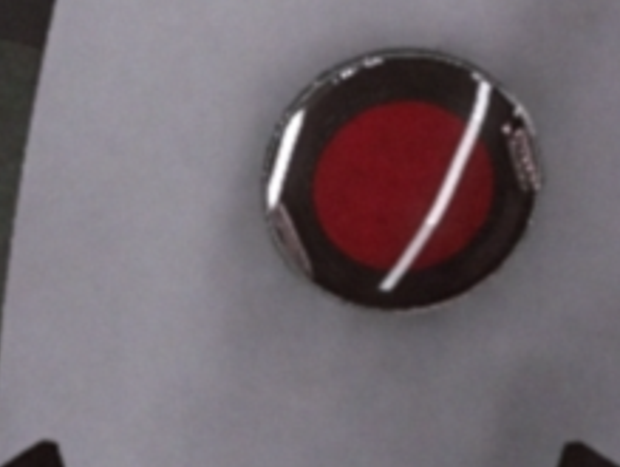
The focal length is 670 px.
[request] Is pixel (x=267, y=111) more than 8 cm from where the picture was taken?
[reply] yes
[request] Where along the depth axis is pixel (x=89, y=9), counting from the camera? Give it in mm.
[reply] 135 mm
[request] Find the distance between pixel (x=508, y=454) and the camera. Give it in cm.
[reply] 19.0 cm
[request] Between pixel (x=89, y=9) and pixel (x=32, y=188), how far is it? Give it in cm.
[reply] 4.6 cm
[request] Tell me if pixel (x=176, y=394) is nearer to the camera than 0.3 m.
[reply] yes
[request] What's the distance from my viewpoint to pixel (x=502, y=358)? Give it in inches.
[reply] 6.8 in
